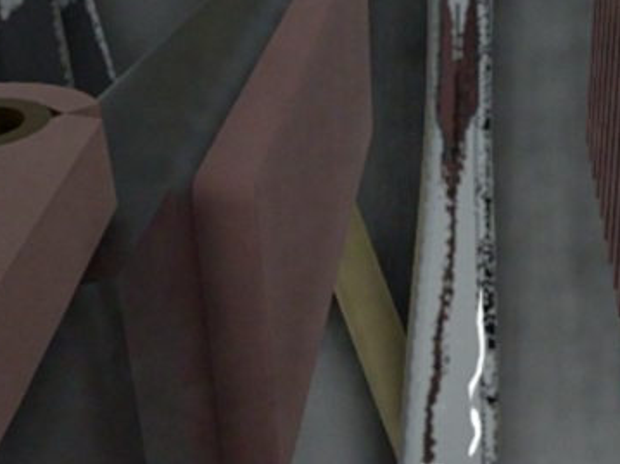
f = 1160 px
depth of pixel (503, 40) about 5.3 inches
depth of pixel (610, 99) about 3.5 inches
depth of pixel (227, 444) about 2.5 inches
